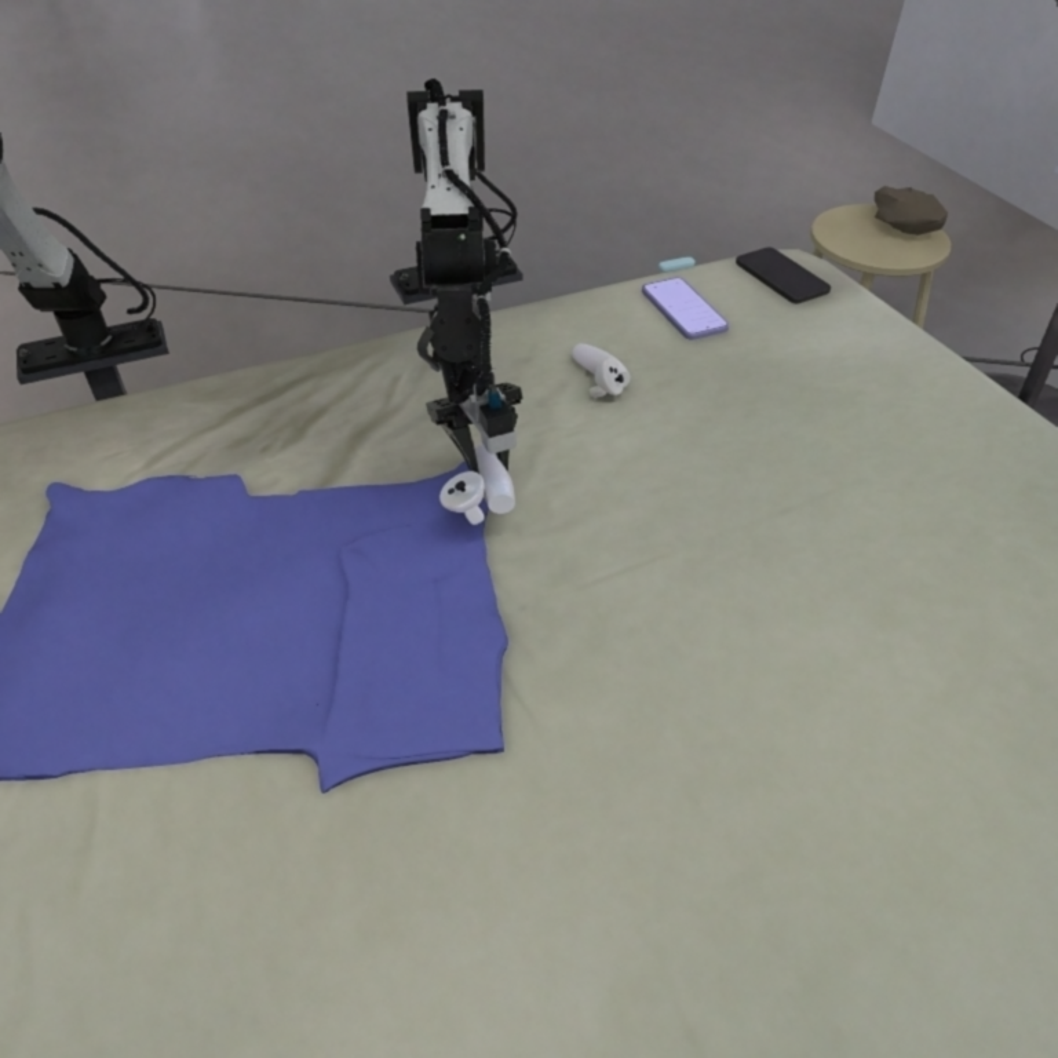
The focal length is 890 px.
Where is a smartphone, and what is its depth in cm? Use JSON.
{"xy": [678, 291], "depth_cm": 145.2}
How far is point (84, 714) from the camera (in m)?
0.888
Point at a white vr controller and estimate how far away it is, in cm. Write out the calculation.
Position in the image: (496, 484)
Edge pixels: (461, 473), (507, 512)
Size in pixels = √((507 - 461)² + (512 - 473)²) = 60 px
Real size ≈ 6.8 cm
Depth = focal length · real size / size in pixels = 890 · 6.8 / 60 = 100.9 cm
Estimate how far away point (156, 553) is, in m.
1.045
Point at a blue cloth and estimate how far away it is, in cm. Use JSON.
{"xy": [141, 649], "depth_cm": 94.3}
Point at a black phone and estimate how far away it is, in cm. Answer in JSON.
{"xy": [763, 261], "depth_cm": 152.3}
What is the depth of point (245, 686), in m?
0.916
